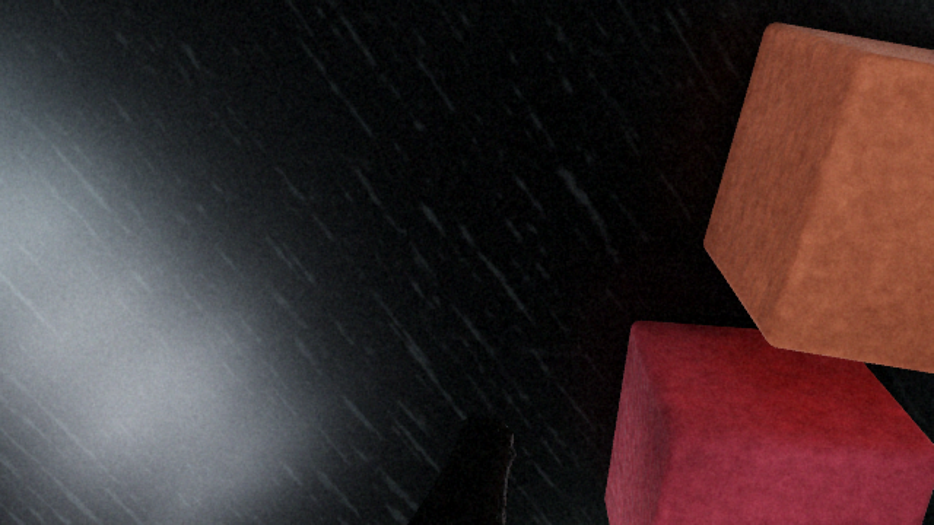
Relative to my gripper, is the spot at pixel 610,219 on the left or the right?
left
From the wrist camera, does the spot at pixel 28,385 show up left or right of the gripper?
left
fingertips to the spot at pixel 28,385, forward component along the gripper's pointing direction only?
~2.6 cm
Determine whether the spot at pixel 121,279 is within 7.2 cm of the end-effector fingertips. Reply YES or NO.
NO
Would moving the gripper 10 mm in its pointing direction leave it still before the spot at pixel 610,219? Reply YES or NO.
YES
